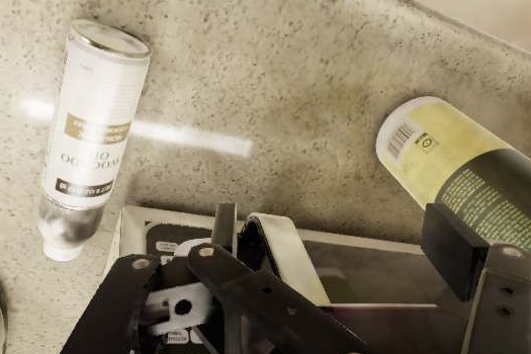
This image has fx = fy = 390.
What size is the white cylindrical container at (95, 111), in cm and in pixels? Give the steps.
Physical size ≈ 19.7 cm
Edges: (59, 260), (114, 25)
Size in the image = √((114 - 59)² + (260 - 25)²) = 241 px
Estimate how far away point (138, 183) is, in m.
0.356
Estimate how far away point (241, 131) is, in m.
0.351
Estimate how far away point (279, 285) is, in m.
0.094
